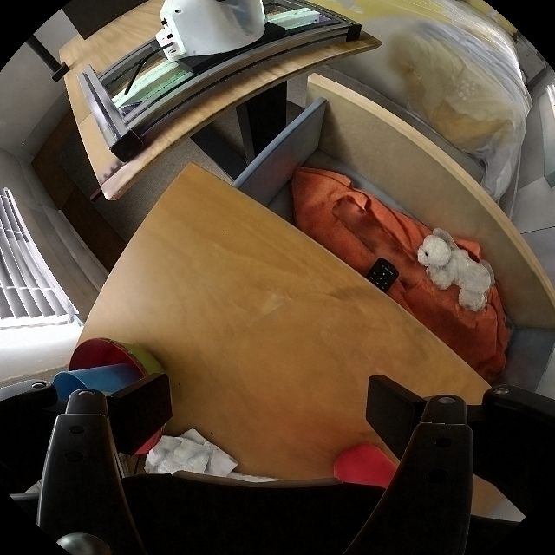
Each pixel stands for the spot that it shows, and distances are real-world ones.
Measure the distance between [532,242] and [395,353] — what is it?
35.80 inches

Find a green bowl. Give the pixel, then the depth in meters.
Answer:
[144,359], 0.184 meters

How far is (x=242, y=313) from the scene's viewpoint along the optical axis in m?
0.215

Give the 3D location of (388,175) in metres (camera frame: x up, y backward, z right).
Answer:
(0.200, -0.403, 0.217)

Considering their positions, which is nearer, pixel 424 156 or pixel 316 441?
pixel 316 441

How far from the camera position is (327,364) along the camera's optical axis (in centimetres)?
20.9

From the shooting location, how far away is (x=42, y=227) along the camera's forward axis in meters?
0.759

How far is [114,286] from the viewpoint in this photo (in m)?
0.221

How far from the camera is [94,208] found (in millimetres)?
1028

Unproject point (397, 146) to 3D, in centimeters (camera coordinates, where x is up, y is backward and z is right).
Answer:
(21.8, -32.2, 20.1)

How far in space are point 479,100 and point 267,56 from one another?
65.9 cm

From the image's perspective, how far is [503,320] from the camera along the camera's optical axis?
1.293 ft

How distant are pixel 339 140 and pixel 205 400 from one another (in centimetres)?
47.9

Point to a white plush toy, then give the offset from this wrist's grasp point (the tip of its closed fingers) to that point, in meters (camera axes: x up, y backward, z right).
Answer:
(460, 268), offset (0.070, -0.240, 0.335)

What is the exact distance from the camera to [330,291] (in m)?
0.215

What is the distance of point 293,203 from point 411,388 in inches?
14.39

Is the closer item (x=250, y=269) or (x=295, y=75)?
(x=250, y=269)

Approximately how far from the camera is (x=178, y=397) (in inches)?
8.23

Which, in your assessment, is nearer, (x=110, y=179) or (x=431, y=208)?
(x=110, y=179)
